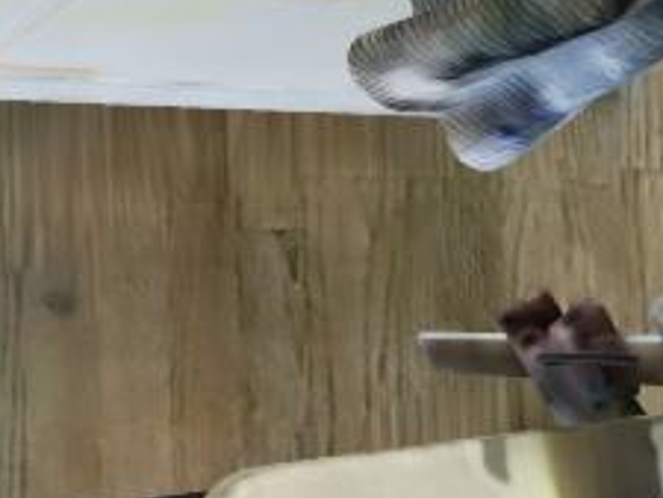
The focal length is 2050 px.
Query: Can you tell if the point at x=60, y=134 is more than 240 cm away from the camera? Answer yes or no.
Result: no
Query: Along the viewing direction, how far away is the point at x=440, y=157? Report lengths in centimetres. Just the number.
Result: 166
Query: Estimate the true distance between the point at x=605, y=464 and the point at x=157, y=346. Report lengths in centimetres. Just the number.
Result: 88
Query: What is the depth value of the point at x=469, y=178? Report lengths in centimetres. Just the number.
Result: 167
Query: how far between the point at x=469, y=178 and the point at x=617, y=470
Report lengths in centimetres. Just the number.
Result: 99
Query: From the camera's viewpoint, is the point at x=617, y=470 closer in than the point at x=157, y=346? Answer yes or no.
Result: yes
